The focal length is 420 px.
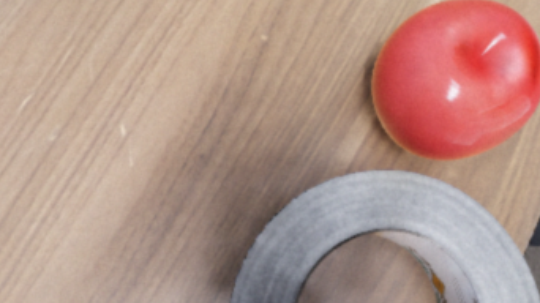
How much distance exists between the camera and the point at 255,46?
0.794 ft

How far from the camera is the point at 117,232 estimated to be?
0.721 ft

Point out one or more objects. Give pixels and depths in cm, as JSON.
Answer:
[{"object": "grey duct tape", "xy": [450, 250], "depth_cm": 16.9}]

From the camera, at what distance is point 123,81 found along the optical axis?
23.7 centimetres

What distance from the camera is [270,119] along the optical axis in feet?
0.765

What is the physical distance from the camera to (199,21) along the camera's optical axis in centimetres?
24.5

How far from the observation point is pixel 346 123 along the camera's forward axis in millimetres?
233

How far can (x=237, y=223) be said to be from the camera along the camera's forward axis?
221 millimetres

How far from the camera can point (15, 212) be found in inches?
8.73

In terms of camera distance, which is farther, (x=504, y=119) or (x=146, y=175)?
(x=146, y=175)

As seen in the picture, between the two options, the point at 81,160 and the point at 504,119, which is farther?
the point at 81,160

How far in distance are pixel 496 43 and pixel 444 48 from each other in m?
0.025

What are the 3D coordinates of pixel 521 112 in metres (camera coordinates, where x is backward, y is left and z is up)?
(-0.172, -0.109, 0.017)

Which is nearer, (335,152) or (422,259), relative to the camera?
(422,259)

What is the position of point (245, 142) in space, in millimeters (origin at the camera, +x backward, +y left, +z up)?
(-230, 13, 5)

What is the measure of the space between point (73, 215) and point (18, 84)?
0.257 ft

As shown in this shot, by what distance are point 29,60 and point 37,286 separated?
0.393 feet

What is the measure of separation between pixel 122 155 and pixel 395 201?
144 millimetres
